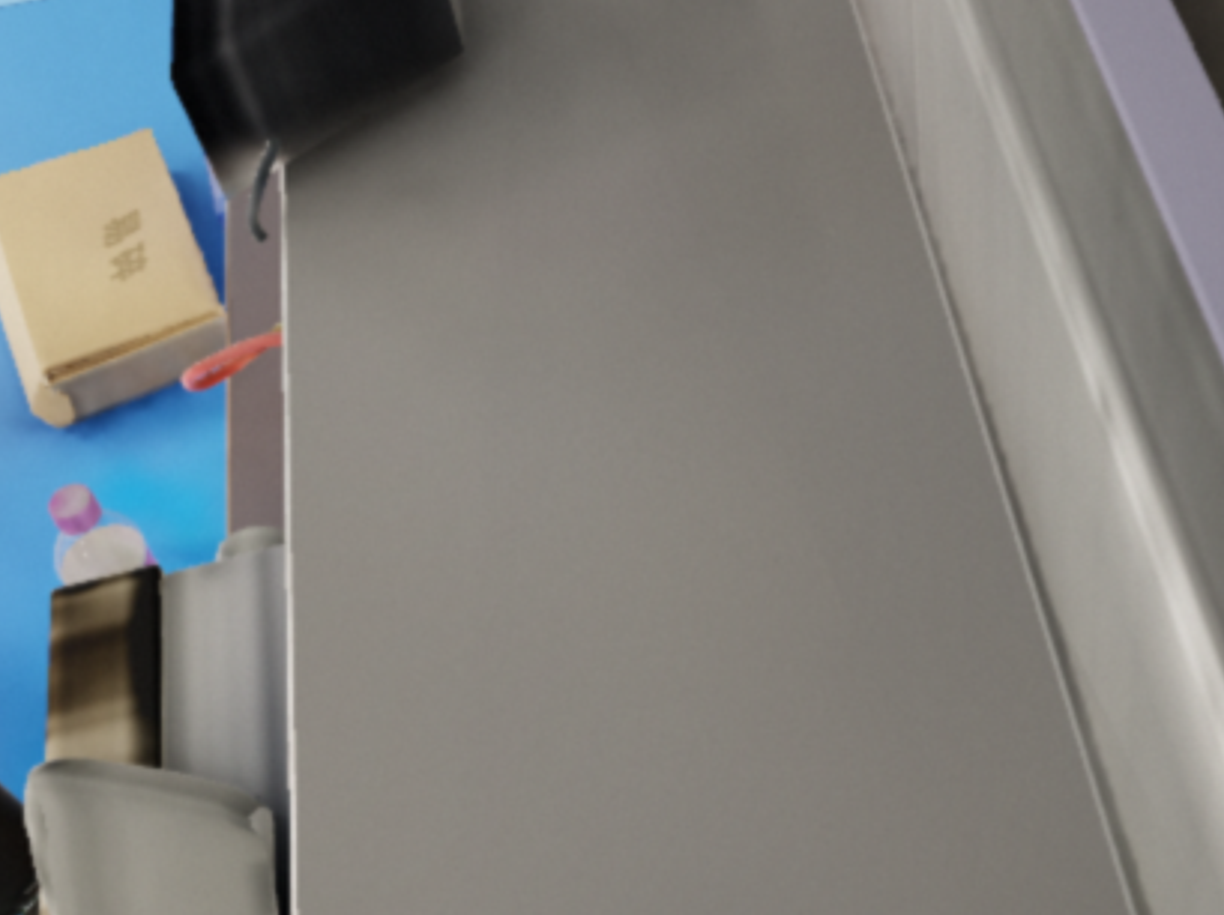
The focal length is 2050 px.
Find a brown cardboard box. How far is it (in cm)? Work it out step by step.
Position in the image: (73, 228)
Endpoints: (0, 311), (200, 245)
Apparent span = sqrt((200 - 0)^2 + (311 - 245)^2) = 211 px
Actual span: about 18.2 cm
Distance from the camera = focal length * actual span / apparent span = 2050 * 18.2 / 211 = 176.8 cm
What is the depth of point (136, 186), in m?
1.755
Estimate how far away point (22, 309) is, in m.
1.677
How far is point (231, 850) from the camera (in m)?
0.725
